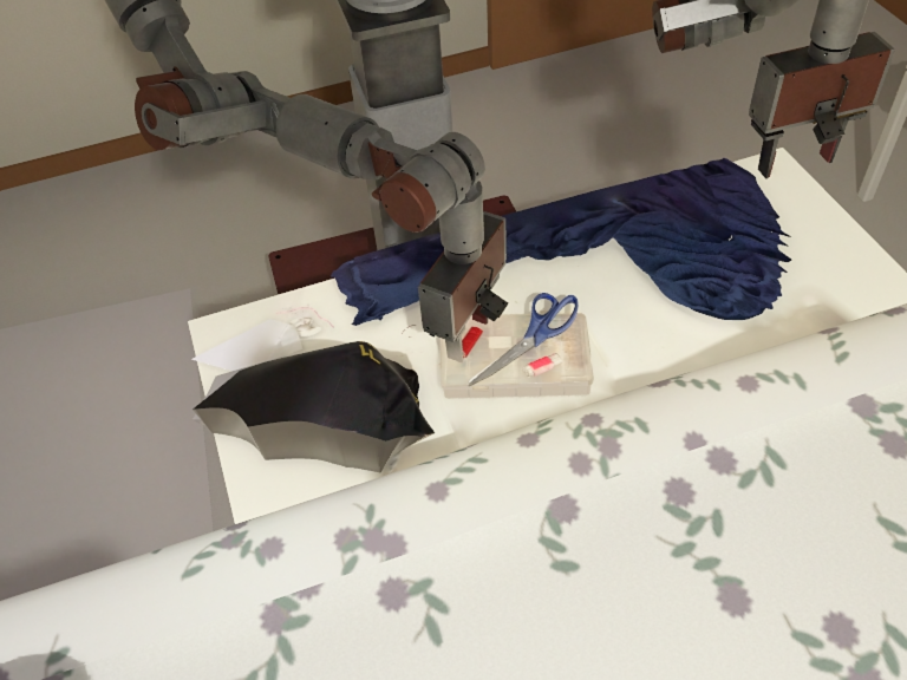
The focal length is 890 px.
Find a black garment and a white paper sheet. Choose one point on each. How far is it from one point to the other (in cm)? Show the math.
Black garment: pixel (340, 414), depth ≈ 108.7 cm
White paper sheet: pixel (273, 339), depth ≈ 129.2 cm
Gap across the image ≈ 15.4 cm
Depth gap = 129.2 − 108.7 = 20.5 cm
Distance = √(gap across the image² + depth gap²) = √(15.4² + 20.5²) = 25.6 cm
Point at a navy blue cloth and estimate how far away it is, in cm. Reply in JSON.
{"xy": [676, 242], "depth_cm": 134.0}
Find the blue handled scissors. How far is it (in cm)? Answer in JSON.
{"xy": [536, 327], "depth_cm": 122.9}
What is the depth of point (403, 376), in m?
1.198
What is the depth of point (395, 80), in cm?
139.2
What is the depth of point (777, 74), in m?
1.044
